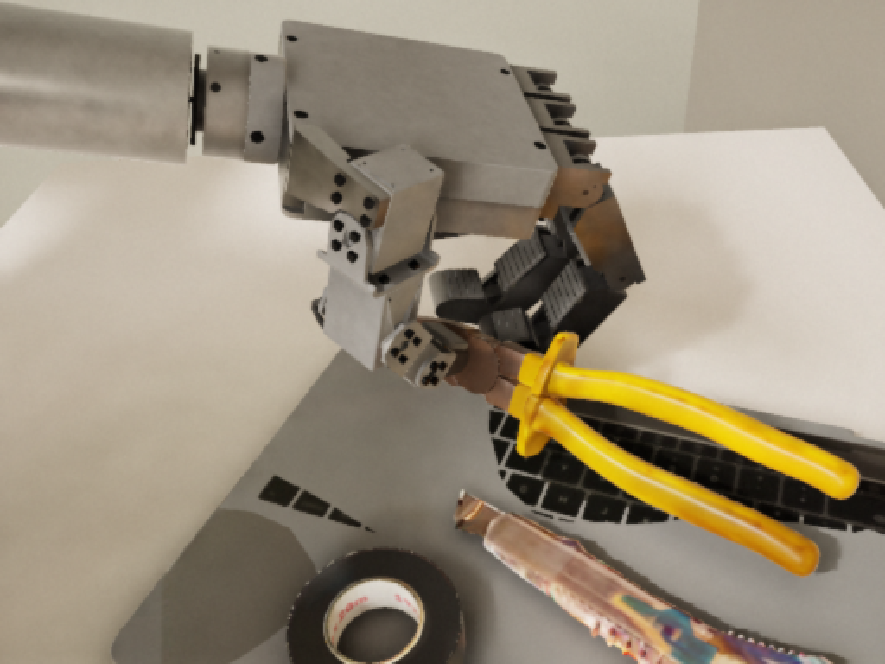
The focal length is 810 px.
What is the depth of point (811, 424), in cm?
39.9
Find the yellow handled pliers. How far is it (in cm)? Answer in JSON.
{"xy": [521, 376], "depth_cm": 36.2}
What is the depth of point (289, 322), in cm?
51.5
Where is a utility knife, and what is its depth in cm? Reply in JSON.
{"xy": [636, 619], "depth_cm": 30.5}
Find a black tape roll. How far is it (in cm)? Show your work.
Pixel: (396, 576)
Opposite edges: (292, 606), (461, 606)
Span in pixels = 461 - 292 = 169 px
Actual span ≈ 6.6 cm
Distance = focal length * actual span / span in pixels = 810 * 6.6 / 169 = 31.6 cm
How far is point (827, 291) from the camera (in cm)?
49.9
